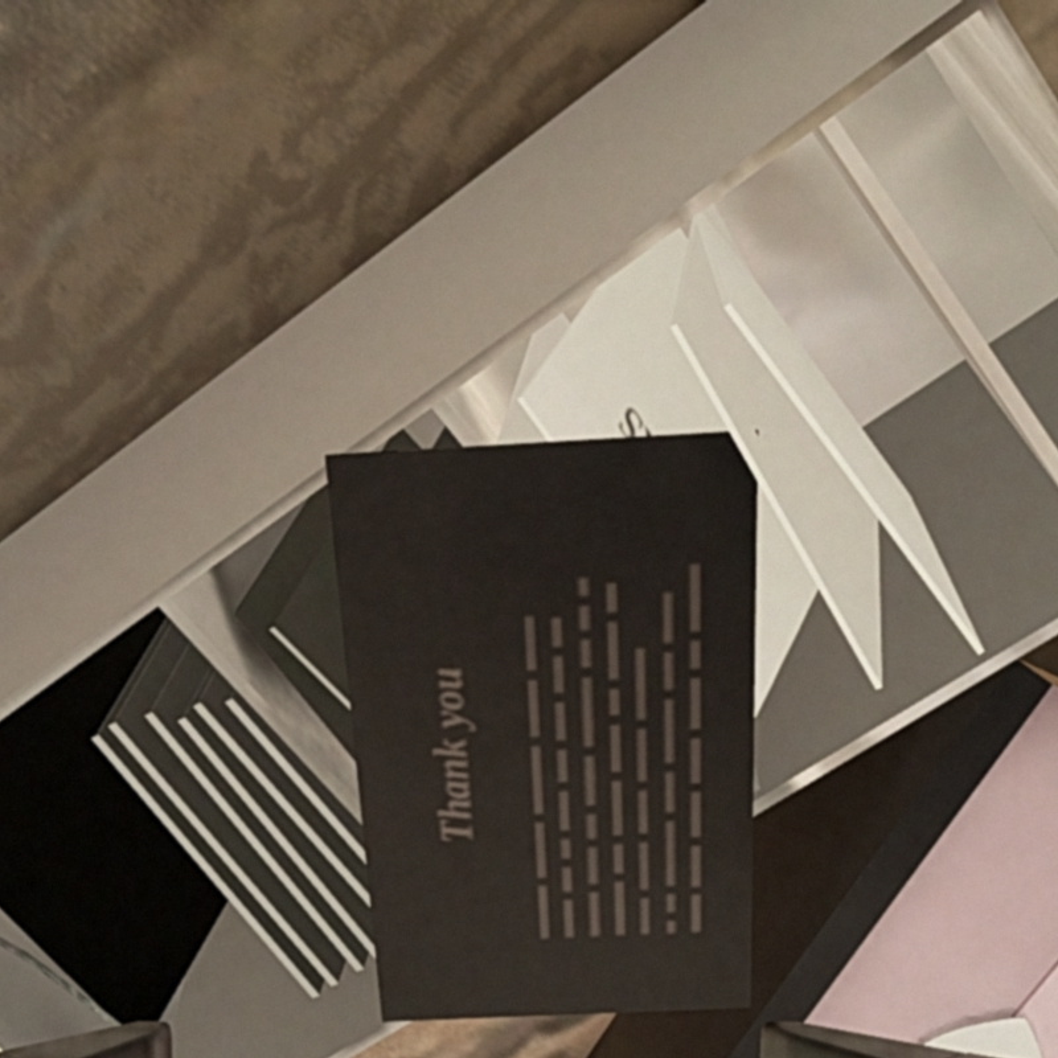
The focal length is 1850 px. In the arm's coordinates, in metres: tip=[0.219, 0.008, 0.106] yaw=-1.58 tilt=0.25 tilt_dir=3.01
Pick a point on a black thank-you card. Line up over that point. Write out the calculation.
Black thank-you card: at (525, 811)
Where the gripper would land: (466, 815)
Offset right in the picture ≈ 0.008 m
Offset up in the picture ≈ 0.001 m
Picture right, in the arm's axes = (cos(yaw), sin(yaw)) = (cos(-1.58), sin(-1.58)) = (-0.009, -1.000)
Picture up, in the arm's axes = (-sin(yaw), cos(yaw)) = (1.000, -0.009)
Move = offset right × picture right + offset up × picture up = 0.008 × (-0.009, -1.000) + 0.001 × (1.000, -0.009) = (0.001, -0.008) m
New position = tip + move = (0.219, 0.008) + (0.001, -0.008) = (0.220, 0.000) m
Length of the move = √(0.001² + (-0.008)²) = 0.008 m
Lined up before moving (within 0.02 m)? 0.008 < 0.02, so yes
